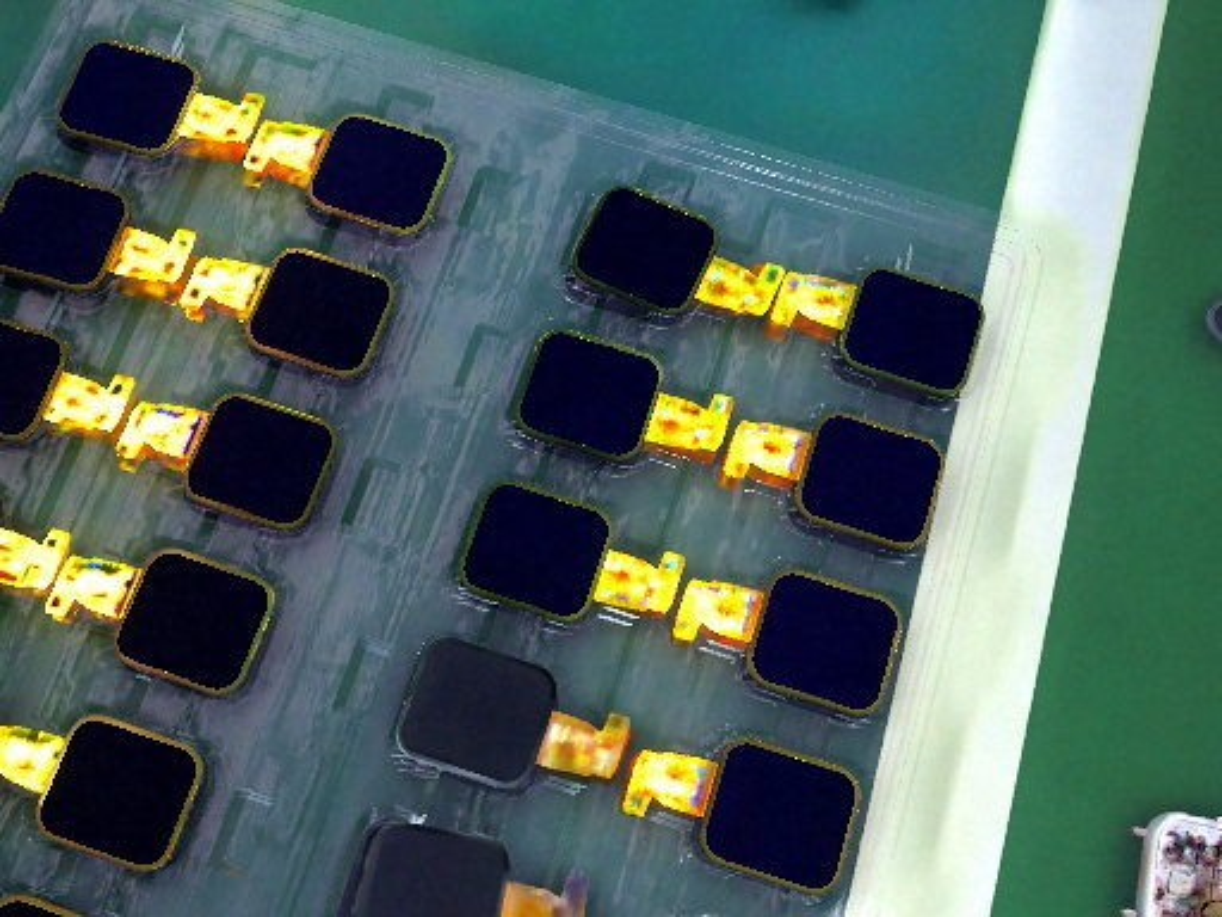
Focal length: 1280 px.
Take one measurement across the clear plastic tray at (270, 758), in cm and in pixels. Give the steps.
Real size ≈ 24.9 cm
Edges: (528, 74), (528, 885)
Apparent size = 885 − 74 = 811 px
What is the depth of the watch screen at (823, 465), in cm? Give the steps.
Real size ≈ 6.2 cm
Edges: (733, 438), (935, 500)
Apparent size = √((935 − 733)² + (500 − 438)²) = 211 px
Distance from the camera = focal length × real size ÷ apparent size = 1280 × 6.2 ÷ 211 = 37.6 cm
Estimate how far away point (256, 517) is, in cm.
37.3
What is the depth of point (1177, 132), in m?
0.423
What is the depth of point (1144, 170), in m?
0.419
